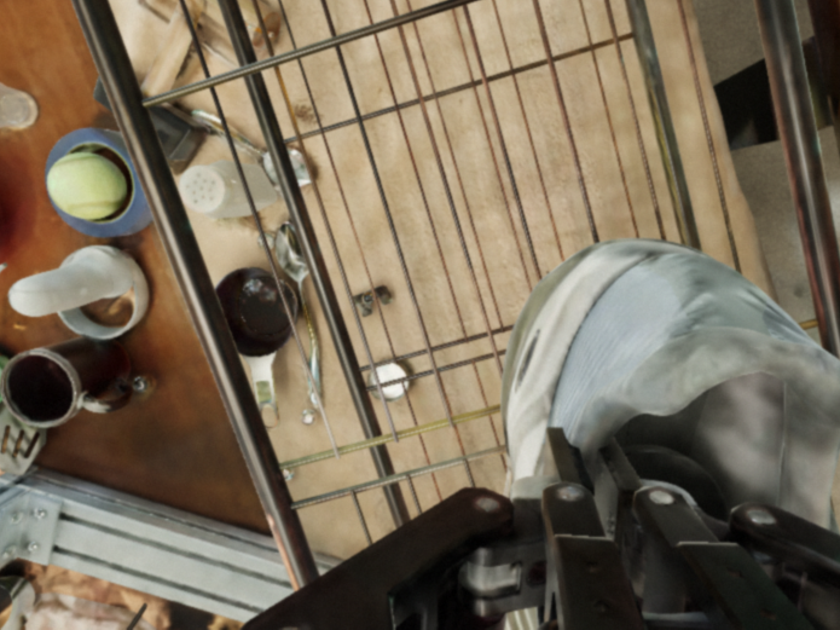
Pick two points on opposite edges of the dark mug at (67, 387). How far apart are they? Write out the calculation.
Actual span ≈ 7.2 cm
Opposite edges: (56, 343), (74, 414)
Apparent span = √((74 - 56)² + (414 - 343)²) = 73 px
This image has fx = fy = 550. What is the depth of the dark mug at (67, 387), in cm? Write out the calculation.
Depth = focal length × actual span / apparent span = 550 × 7.2 / 73 = 54.2 cm
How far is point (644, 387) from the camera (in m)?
0.125
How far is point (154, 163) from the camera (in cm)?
24.7
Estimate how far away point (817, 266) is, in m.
0.249
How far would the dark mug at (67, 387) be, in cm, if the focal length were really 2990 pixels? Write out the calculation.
Depth = focal length × actual span / apparent span = 2990 × 7.2 / 73 = 294.9 cm
